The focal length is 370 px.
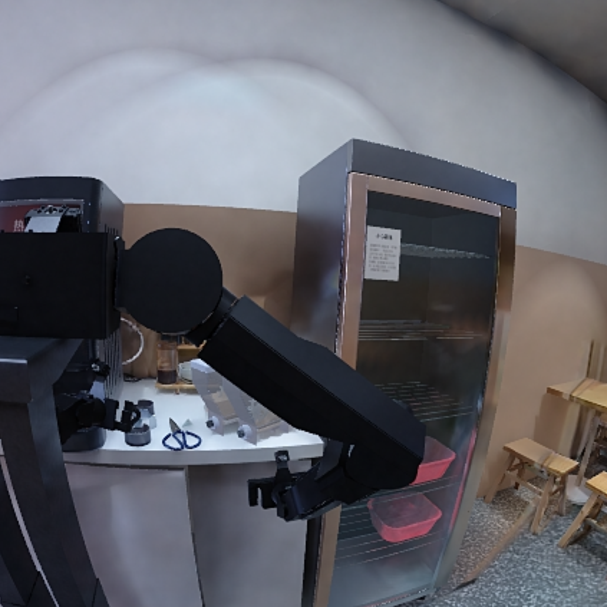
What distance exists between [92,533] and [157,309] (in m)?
0.908

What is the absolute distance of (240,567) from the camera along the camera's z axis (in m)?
1.002

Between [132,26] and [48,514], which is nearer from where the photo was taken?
[48,514]

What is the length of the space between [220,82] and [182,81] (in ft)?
0.521

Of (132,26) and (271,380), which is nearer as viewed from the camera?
(271,380)

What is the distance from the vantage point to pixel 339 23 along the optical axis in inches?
57.93

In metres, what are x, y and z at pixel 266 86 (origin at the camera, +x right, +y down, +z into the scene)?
(-0.162, -0.932, 1.420)

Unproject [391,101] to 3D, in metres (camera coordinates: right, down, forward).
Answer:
(0.417, -0.975, 1.586)

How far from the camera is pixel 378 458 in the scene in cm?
44.9

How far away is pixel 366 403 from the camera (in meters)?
0.459

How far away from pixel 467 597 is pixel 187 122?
239.3 centimetres

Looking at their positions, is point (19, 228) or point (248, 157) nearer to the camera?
point (19, 228)

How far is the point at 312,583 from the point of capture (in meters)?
1.031

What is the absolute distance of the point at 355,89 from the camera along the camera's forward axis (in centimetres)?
153.1

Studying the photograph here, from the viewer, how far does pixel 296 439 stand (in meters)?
0.982

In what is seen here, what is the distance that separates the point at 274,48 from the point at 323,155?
56.7 centimetres

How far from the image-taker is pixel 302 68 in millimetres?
1452
